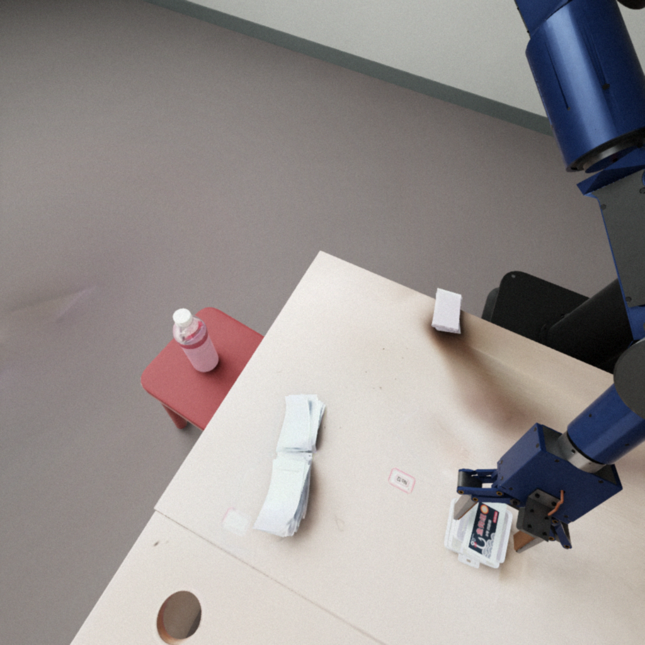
Q: Find the distance between the spot at (68, 422) and the camera. In cm, please. No need to be exact. Digits only.
A: 125
Q: In terms of depth, which comes first from the camera: the plastic bottle located at (202, 342) or the clear hook box located at (506, 521)?
A: clear hook box
Q: What's the difference between how far the spot at (181, 378) is and how far the spot at (629, 354) is from the camera? In cm, please. No need to be exact. Digits only.
A: 65
Q: Estimate the real-world distance between the clear hook box located at (506, 521) and the spot at (269, 259). In cm, please. No need to be exact. Digits only.
A: 137
Q: Does the gap between the lens and the spot at (324, 159) exceed 500 centimeters?
A: No
